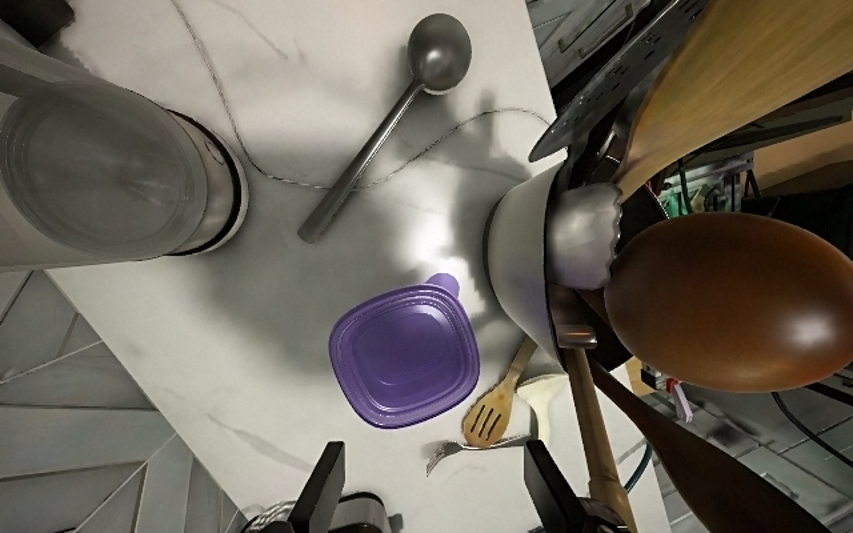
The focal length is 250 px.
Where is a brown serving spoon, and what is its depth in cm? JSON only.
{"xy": [759, 273], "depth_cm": 8.9}
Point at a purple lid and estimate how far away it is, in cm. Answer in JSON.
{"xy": [412, 357], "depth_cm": 30.5}
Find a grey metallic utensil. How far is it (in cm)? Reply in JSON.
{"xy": [448, 55], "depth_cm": 29.2}
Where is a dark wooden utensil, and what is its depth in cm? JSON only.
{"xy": [703, 484], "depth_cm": 17.2}
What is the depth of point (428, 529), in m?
0.425
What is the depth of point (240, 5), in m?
0.267
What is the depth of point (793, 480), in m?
0.754
